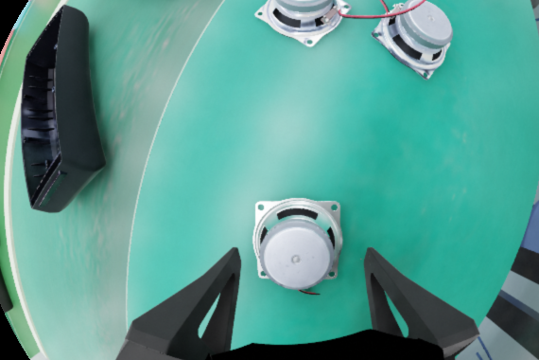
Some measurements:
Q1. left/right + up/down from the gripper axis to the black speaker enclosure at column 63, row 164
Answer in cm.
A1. left by 18.1 centimeters, up by 5.9 centimeters

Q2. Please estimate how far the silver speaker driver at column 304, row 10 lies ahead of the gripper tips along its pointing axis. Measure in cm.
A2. 8.6 centimeters

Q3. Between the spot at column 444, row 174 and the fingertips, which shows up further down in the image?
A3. the fingertips

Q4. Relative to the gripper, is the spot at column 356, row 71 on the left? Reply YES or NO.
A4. NO

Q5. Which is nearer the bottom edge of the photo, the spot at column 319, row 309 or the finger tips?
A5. the spot at column 319, row 309

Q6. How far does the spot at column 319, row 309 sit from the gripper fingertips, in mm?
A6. 78 millimeters

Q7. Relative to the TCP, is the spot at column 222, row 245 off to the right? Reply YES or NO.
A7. NO

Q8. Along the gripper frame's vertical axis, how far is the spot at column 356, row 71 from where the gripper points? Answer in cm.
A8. up by 9.5 centimeters

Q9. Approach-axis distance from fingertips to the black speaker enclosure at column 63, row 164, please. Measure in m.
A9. 0.008 meters

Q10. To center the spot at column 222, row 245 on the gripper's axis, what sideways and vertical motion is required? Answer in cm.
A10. left by 6.3 centimeters, down by 2.7 centimeters

